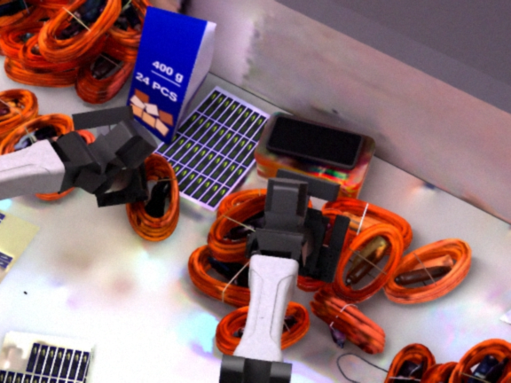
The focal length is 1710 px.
real length of the black phone at pixel (338, 152):
15 centimeters
distance the black phone at pixel (338, 152) to the orange cable coil at pixel (165, 186):
28 centimeters
the orange cable coil at pixel (165, 186) depth estimate:
273 centimeters
